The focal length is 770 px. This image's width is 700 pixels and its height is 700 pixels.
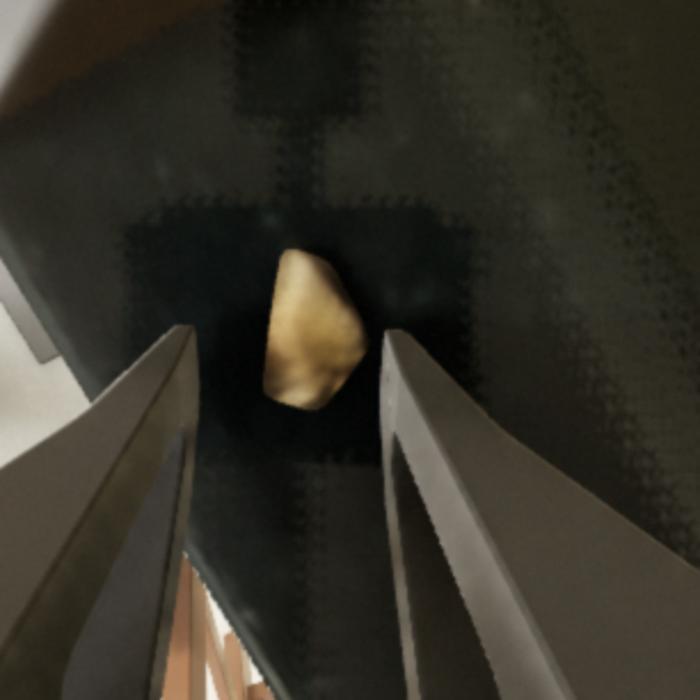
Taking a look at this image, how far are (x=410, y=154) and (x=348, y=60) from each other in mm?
17

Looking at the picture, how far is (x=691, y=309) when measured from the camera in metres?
0.129

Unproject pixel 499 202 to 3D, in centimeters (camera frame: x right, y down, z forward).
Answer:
(2.3, -2.3, 12.1)

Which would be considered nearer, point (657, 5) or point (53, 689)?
point (53, 689)

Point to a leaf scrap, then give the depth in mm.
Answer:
(316, 335), 120 mm

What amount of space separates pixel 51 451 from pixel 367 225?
0.209ft

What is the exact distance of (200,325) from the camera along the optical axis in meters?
0.125

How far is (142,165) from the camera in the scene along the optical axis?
115 millimetres

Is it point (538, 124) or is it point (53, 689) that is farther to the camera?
point (538, 124)

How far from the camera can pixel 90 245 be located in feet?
0.391

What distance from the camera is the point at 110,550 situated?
0.237ft

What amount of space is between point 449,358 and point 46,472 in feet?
0.243

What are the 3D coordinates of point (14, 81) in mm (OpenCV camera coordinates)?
(-52, -41, 109)

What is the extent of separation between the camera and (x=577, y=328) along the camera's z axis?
5.06 inches

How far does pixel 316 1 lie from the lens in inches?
4.25

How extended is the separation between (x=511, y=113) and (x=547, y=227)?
19mm

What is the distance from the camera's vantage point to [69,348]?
125 millimetres
